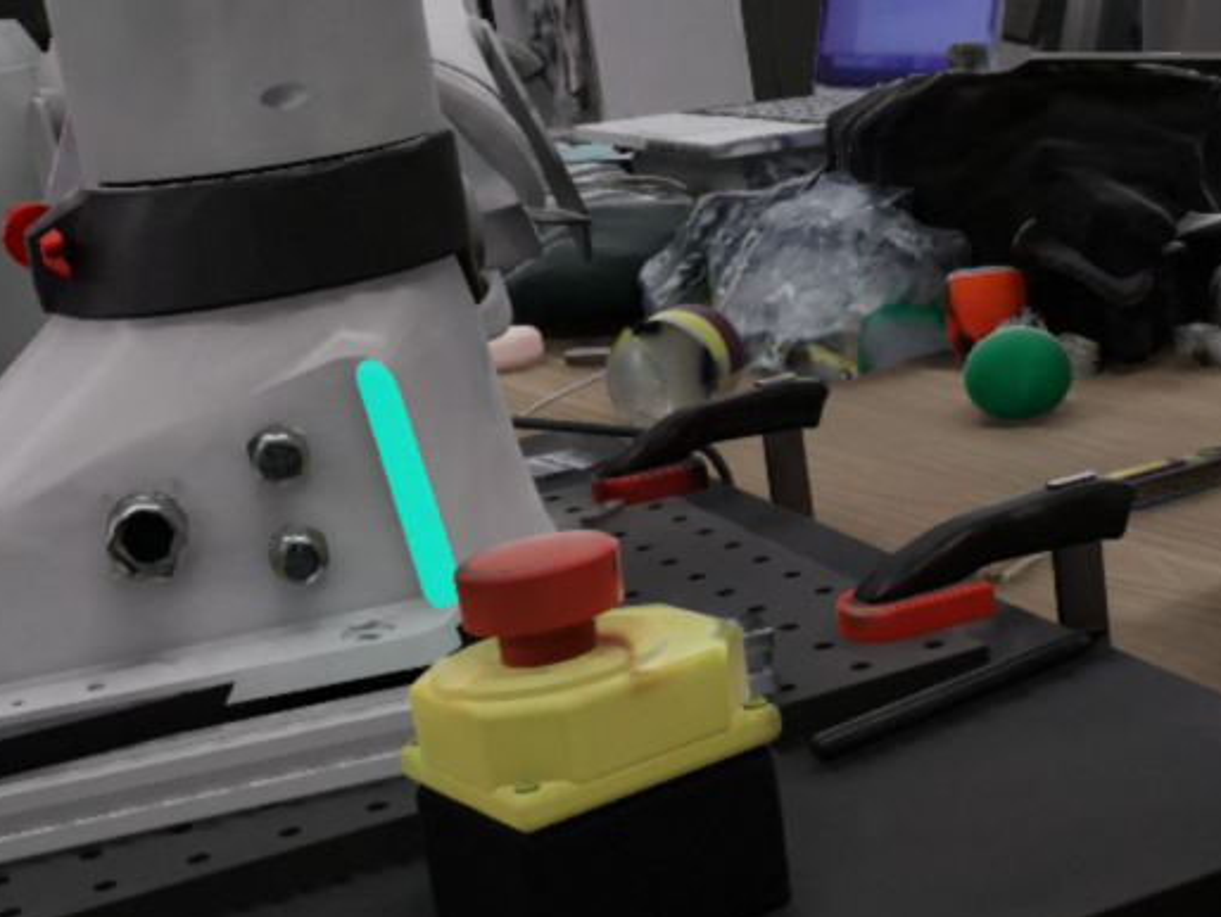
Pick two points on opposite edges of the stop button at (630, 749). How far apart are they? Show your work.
Real size ≈ 9.3 cm
Opposite edges: (415, 798), (778, 717)
Apparent size = √((778 − 415)² + (798 − 717)²) = 372 px
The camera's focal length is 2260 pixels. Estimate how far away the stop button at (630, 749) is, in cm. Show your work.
Distance from the camera = focal length × real size / apparent size = 2260 × 9.3 / 372 = 56.5 cm
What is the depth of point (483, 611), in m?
0.523
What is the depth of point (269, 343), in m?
0.649
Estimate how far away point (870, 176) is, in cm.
144.1
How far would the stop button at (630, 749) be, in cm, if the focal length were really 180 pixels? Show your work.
Distance from the camera = focal length × real size / apparent size = 180 × 9.3 / 372 = 4.5 cm
